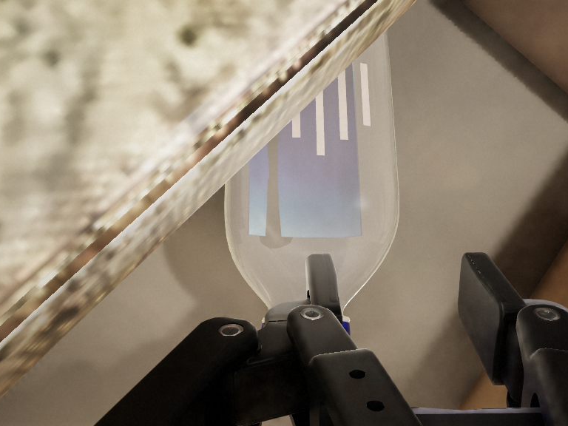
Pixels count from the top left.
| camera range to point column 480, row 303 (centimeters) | 14.4 |
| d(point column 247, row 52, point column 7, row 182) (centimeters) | 4.6 |
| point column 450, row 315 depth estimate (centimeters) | 23.0 |
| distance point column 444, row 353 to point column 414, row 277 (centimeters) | 3.4 |
